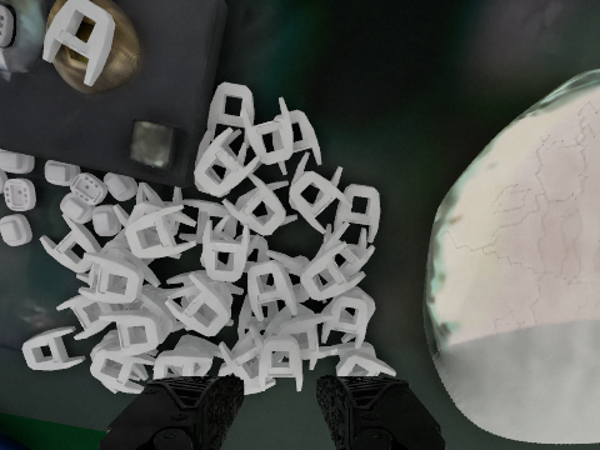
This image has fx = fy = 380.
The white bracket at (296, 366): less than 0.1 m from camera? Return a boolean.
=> False
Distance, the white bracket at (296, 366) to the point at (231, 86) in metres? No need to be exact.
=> Approx. 0.14 m
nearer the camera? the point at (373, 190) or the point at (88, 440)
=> The point at (373, 190)
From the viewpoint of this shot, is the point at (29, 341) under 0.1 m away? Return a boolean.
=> False
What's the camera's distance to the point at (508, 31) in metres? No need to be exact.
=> Approx. 0.19 m
